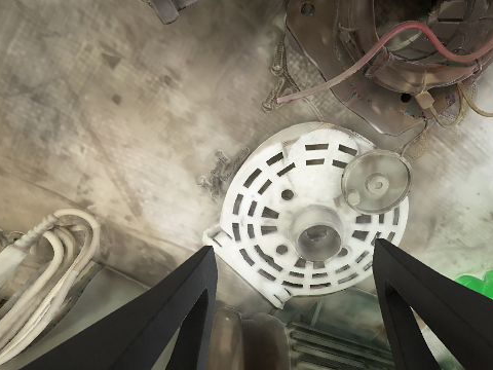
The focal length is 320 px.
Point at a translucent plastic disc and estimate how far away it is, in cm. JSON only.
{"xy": [371, 188], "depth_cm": 19.8}
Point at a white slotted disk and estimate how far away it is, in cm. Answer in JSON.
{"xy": [319, 206], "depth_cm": 21.1}
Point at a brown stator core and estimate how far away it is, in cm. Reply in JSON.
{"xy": [421, 67], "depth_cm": 12.6}
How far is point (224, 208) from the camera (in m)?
0.209
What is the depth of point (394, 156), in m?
0.191
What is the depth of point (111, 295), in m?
0.239
